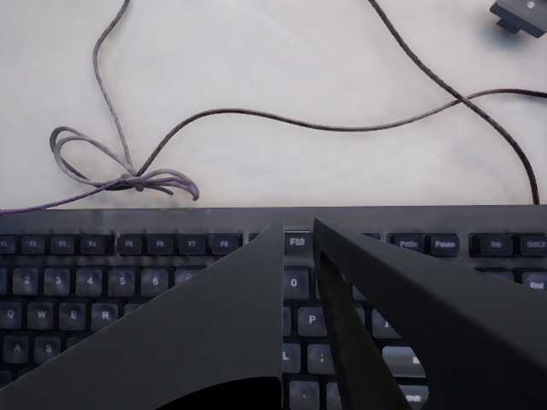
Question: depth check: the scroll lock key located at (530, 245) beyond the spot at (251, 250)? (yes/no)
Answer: yes

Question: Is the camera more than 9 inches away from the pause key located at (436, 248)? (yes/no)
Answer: no

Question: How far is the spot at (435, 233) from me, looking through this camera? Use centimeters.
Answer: 11.0 centimeters

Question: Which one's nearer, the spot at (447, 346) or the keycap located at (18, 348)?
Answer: the spot at (447, 346)

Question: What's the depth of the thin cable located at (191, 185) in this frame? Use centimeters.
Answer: 11.0 centimeters

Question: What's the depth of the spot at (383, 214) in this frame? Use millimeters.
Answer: 110 millimeters

